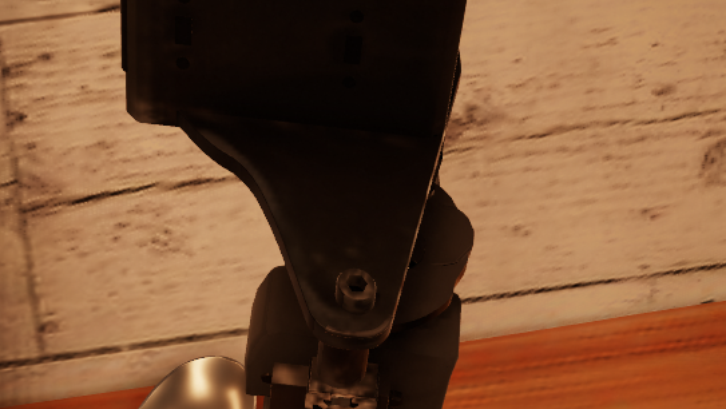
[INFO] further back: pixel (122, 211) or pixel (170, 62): Pixel (122, 211)
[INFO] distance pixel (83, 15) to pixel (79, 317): 9 cm
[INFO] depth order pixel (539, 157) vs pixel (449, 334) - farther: Pixel (539, 157)
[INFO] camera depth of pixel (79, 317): 50 cm
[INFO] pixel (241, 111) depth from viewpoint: 28 cm
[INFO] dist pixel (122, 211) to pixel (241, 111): 20 cm
